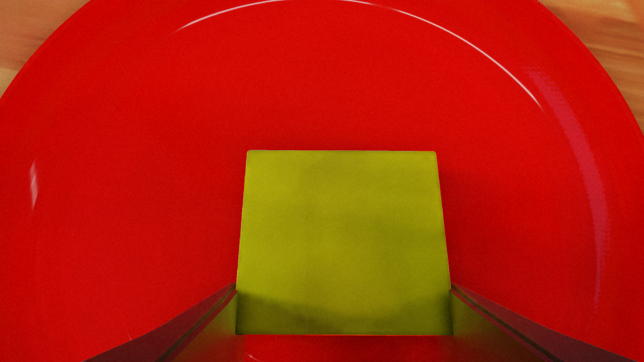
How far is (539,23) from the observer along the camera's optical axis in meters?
0.161

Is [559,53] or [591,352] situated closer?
[591,352]

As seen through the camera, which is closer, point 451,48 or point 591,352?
point 591,352

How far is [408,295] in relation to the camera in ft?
0.336

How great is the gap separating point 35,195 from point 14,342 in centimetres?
4.1

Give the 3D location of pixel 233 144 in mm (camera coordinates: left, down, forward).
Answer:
(27, -11, 165)

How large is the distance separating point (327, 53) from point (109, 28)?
6.7 cm

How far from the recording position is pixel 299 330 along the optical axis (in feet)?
0.325

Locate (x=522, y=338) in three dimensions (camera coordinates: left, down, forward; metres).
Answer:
(-0.025, 0.020, 0.070)

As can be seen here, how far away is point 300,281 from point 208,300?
19 mm

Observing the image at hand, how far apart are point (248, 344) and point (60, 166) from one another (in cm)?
7.7

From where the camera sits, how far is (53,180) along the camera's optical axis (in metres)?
0.163

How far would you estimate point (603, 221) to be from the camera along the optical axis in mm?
155

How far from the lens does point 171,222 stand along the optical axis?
158 mm

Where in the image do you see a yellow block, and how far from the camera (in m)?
[319, 222], 0.109 m

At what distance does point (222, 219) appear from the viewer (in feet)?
0.518

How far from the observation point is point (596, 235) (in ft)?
0.510

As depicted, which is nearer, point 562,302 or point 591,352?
point 591,352
